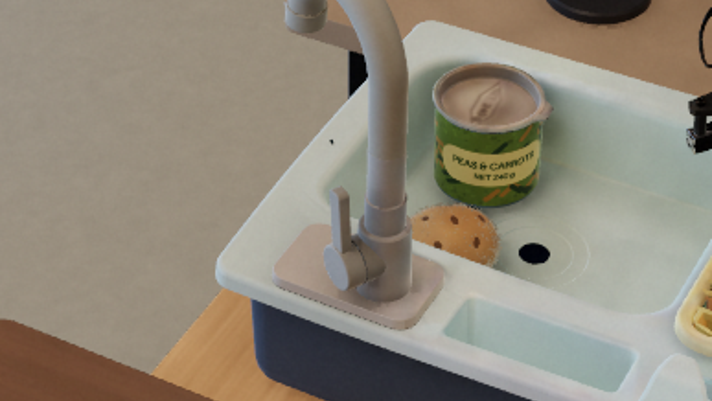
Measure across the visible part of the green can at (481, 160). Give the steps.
Physical size ~ 6.2 cm
Edge pixels: (434, 155), (539, 168)
Apparent size = sqrt((539 - 434)**2 + (168 - 155)**2) = 106 px
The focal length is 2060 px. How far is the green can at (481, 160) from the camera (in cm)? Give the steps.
Depth = focal length * physical size / apparent size = 2060 * 6.2 / 106 = 120.5 cm
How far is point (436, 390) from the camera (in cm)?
106.8
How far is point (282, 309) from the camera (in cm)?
108.7
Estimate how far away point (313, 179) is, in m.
1.155
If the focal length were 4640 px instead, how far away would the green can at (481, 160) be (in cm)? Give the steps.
Depth = focal length * physical size / apparent size = 4640 * 6.2 / 106 = 271.4 cm
